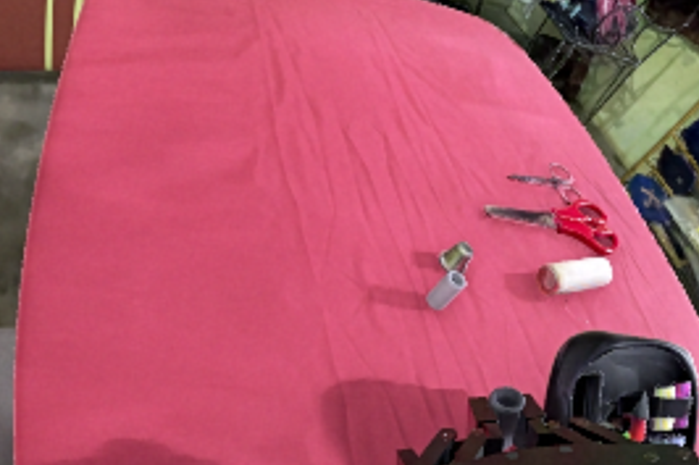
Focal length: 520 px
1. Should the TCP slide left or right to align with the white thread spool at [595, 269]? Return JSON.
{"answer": "right"}
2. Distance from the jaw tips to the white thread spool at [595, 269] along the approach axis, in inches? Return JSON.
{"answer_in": 6.5}
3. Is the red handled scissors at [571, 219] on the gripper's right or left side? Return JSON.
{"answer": "right"}
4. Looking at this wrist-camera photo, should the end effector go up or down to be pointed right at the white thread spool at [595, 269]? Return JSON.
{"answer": "up"}
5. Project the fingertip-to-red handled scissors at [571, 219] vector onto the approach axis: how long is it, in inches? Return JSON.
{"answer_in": 8.7}
